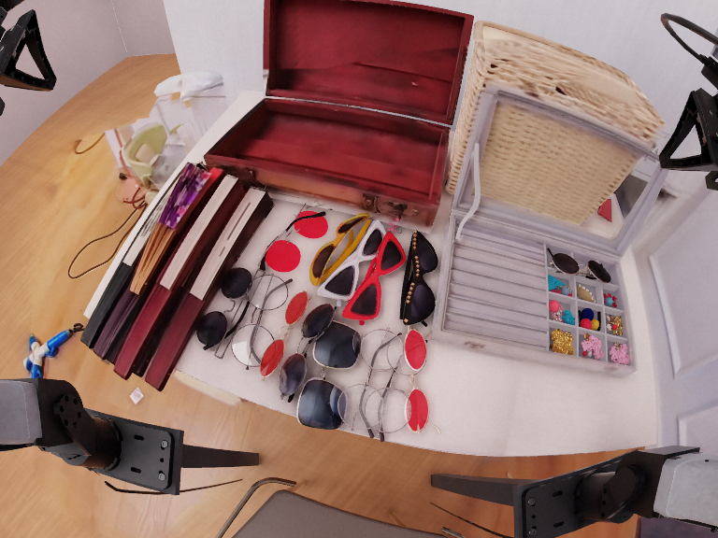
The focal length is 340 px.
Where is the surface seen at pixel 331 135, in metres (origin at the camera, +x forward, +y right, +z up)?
(0.601, -0.052, 0.252)

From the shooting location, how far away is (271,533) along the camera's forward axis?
518mm

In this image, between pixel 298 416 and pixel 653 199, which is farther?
pixel 653 199

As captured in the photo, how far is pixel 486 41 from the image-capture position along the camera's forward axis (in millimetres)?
395

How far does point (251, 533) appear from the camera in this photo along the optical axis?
20.22 inches

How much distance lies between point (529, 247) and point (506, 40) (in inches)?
13.25

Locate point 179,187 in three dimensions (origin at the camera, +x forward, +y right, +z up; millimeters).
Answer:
(430, -259, 118)

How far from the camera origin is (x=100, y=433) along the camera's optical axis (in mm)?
258

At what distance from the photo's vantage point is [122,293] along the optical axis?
0.391m

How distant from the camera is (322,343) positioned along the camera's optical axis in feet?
1.259

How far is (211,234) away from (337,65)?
39.9 cm

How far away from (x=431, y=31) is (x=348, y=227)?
1.278 feet

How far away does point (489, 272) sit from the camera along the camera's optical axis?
44.3 cm

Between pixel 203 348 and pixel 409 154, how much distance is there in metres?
0.463

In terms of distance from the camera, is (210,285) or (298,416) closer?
(298,416)

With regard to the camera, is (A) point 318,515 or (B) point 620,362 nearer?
(B) point 620,362

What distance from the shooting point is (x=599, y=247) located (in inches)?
18.31

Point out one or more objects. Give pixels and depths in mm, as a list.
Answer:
- red cat eye sunglasses [363, 311]: 416 mm
- dark red wooden chest [308, 162]: 554 mm
- dark square sunglasses [325, 393]: 356 mm
- folded fan [175, 273]: 404 mm
- beige wicker basket [531, 82]: 346 mm
- black round sunglasses [569, 265]: 436 mm
